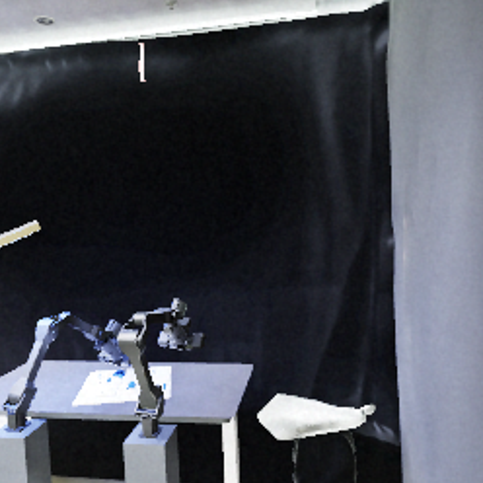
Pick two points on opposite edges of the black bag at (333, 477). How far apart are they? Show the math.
Actual size: about 29.2 cm
Edges: (294, 480), (356, 476)
Size in the image = sqrt((356 - 294)^2 + (480 - 476)^2) = 62 px
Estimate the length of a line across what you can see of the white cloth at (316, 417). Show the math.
Actual size: about 48.6 cm
Edges: (259, 417), (365, 417)
Size in the image = 365 - 259 = 106 px
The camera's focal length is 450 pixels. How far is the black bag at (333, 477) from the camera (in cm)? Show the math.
Distance = focal length * actual size / size in the image = 450 * 29.2 / 62 = 211.9 cm
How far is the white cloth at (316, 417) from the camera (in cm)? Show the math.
Distance = focal length * actual size / size in the image = 450 * 48.6 / 106 = 206.3 cm
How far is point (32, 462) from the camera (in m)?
1.59
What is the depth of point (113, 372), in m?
2.13
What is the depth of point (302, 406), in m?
2.18
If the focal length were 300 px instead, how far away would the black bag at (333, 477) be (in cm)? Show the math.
Distance = focal length * actual size / size in the image = 300 * 29.2 / 62 = 141.3 cm
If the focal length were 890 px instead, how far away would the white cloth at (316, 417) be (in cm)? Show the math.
Distance = focal length * actual size / size in the image = 890 * 48.6 / 106 = 408.1 cm
